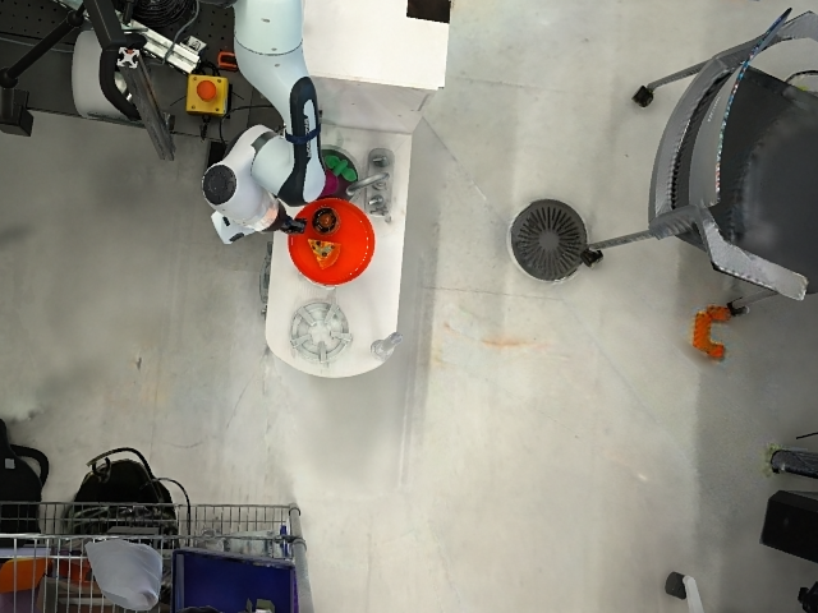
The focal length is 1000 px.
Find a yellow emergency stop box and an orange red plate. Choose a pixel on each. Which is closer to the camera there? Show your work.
Yellow emergency stop box: pixel (206, 88), depth ≈ 192.4 cm
Orange red plate: pixel (355, 230), depth ≈ 211.7 cm
Comparison: 192.4 < 211.7
Answer: yellow emergency stop box
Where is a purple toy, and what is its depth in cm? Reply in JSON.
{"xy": [331, 178], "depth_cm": 231.4}
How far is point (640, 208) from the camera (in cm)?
288.1
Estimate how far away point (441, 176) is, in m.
2.81
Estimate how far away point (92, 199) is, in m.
2.67
